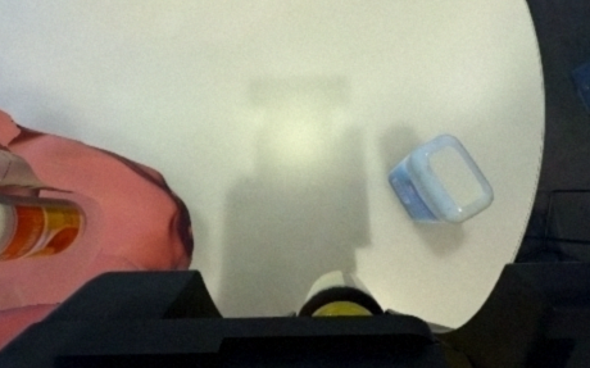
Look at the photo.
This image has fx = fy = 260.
Prompt: So how far away from us is the white capped bottle at (31, 235) in this picture? A rough figure will do.
Response: 25 centimetres

Prompt: What's the camera depth reading for the surface at (299, 159)? A rough figure will do.
Response: 28 centimetres

Prompt: For this image, determine the depth of the surface at (33, 76). A rough figure will do.
Response: 35 centimetres

Prompt: what is distance of the surface at (445, 367) to the camera
A rough figure will do.
Response: 3 centimetres

Prompt: Has the surface at (250, 51) got more than 20 centimetres of space between it and the camera? Reply YES or NO.
Response: YES

Prompt: Please tell me the depth of the surface at (200, 158) as seen from the camera. A rough figure will do.
Response: 30 centimetres

